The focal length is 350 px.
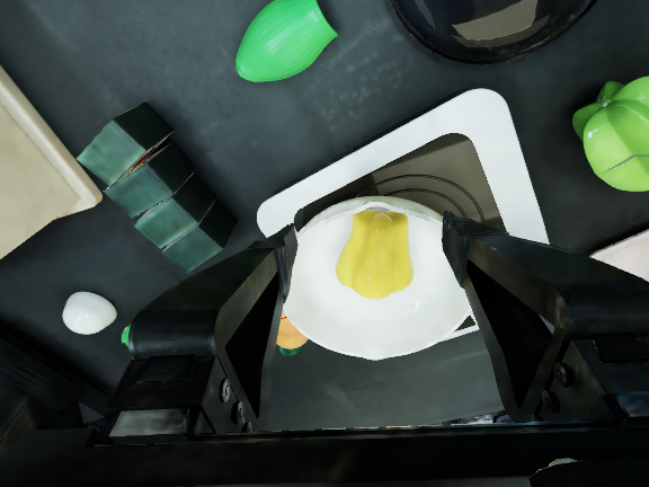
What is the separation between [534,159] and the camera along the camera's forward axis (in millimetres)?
218

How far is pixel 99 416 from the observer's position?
1.265 feet

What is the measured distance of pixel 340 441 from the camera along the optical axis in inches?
2.51

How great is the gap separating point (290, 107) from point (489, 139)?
0.12 metres

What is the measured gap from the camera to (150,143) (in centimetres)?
20.1

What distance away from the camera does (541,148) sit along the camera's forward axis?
0.21 m

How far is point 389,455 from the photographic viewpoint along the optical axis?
0.06m

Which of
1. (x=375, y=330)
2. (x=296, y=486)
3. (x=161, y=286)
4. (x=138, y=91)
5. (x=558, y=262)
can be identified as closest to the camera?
(x=296, y=486)

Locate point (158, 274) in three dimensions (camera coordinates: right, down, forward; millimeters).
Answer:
(-137, 26, 301)

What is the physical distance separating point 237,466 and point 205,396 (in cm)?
1.6

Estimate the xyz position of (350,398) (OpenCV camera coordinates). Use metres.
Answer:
(0.030, 0.171, 0.388)

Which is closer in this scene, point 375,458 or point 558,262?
point 375,458

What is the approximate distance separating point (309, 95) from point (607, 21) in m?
0.16

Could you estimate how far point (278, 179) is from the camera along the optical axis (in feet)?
0.79

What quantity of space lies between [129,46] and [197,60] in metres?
0.04

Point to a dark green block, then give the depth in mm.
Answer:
(133, 192), 211 mm

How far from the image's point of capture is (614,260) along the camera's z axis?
254 millimetres

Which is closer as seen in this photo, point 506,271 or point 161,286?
point 506,271

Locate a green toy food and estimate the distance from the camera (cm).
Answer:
(614,132), 17.2 cm
